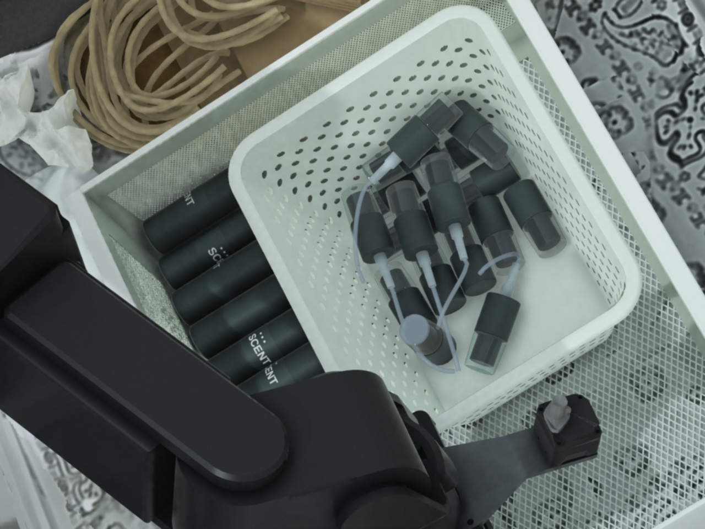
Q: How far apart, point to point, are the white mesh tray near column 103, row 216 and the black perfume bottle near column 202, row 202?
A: 0.06 metres
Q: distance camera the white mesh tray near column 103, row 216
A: 1.41 metres
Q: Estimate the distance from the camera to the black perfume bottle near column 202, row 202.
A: 1.44 metres
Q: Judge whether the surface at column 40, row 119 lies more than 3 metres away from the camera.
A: no
